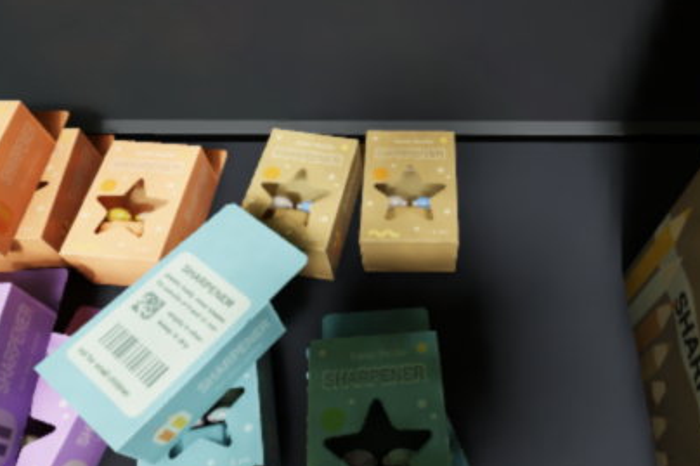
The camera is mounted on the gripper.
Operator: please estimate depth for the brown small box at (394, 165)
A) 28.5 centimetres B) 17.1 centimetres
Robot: A
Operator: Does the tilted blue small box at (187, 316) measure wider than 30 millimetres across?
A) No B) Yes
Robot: B
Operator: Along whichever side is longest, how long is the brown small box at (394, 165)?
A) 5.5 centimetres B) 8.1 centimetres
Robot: B
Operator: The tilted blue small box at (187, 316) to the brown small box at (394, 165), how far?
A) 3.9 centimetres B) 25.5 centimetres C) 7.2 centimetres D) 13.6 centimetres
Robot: D
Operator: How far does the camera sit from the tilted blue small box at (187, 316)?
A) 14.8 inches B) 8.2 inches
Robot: B
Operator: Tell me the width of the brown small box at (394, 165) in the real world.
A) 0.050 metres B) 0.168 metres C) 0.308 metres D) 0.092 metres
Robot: A
